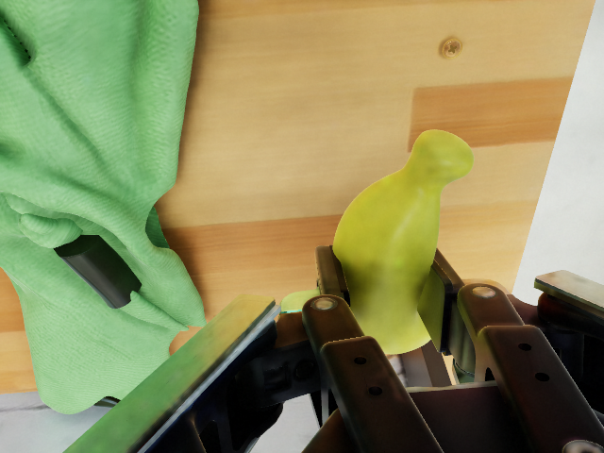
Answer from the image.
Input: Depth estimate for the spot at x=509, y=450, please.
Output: Somewhere near 3.3 in.
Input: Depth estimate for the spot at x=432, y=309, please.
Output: Somewhere near 5.8 in.
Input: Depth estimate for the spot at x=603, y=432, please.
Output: Somewhere near 3.1 in.
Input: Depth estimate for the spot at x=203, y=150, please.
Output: Somewhere near 8.4 in.
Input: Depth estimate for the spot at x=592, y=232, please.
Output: Somewhere near 40.4 in.
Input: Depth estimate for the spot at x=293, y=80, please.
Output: Somewhere near 7.8 in.
